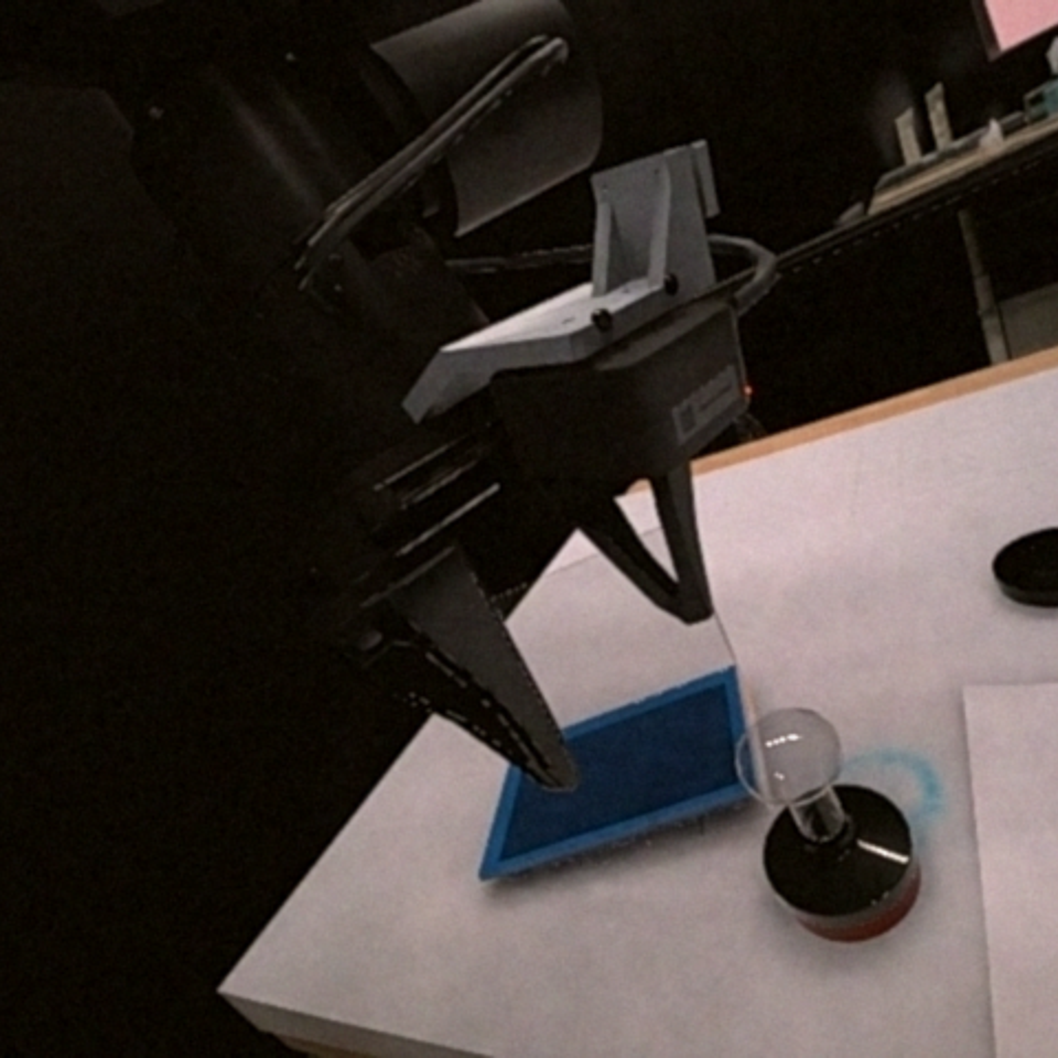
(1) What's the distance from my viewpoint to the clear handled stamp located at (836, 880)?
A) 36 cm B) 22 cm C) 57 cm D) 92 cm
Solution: B
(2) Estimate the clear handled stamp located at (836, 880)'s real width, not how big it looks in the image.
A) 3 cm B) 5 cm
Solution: B
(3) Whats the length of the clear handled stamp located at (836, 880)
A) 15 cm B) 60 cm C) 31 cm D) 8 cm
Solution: D
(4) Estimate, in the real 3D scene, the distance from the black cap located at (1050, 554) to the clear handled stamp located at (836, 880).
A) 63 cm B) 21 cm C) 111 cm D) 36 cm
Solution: B
